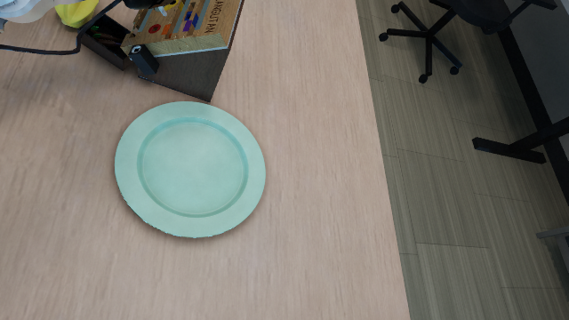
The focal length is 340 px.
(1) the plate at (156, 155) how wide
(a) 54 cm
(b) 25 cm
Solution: b
